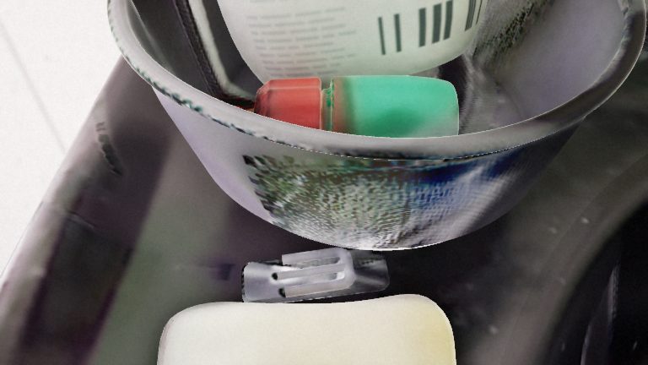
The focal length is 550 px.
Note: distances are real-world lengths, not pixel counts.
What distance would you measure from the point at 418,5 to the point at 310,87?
0.040 meters

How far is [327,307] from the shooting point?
0.541 ft

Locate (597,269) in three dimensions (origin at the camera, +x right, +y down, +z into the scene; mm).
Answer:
(95, 30, 192)

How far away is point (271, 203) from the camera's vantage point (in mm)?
148

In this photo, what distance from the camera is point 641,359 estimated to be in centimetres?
24.8

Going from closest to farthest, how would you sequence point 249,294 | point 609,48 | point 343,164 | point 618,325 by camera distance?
point 343,164, point 609,48, point 249,294, point 618,325

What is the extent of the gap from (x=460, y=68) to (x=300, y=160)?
11.8cm

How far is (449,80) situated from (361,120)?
0.245ft

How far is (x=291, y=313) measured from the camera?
0.538 feet

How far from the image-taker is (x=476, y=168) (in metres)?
0.127

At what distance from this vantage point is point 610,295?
0.206 m

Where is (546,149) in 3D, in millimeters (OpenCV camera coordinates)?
(54, -8, 136)

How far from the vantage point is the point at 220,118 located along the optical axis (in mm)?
116

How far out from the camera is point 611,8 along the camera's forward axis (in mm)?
155

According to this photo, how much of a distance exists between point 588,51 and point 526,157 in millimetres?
55

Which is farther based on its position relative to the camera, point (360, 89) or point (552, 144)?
point (360, 89)

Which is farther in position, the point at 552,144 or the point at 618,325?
the point at 618,325
